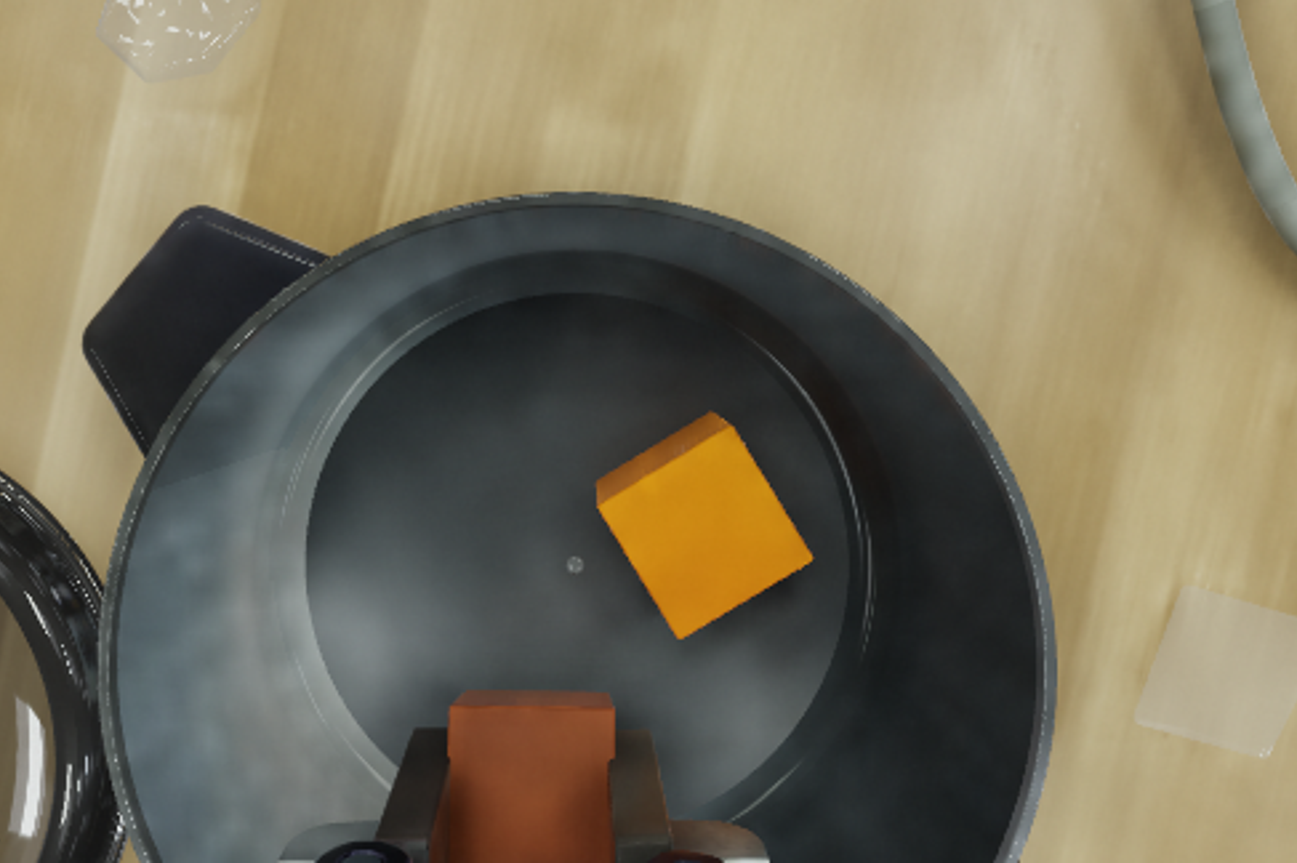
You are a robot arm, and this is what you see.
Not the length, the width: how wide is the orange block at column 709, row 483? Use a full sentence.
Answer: A grasp on the orange block at column 709, row 483 requires a jaw opening of about 1 inch.
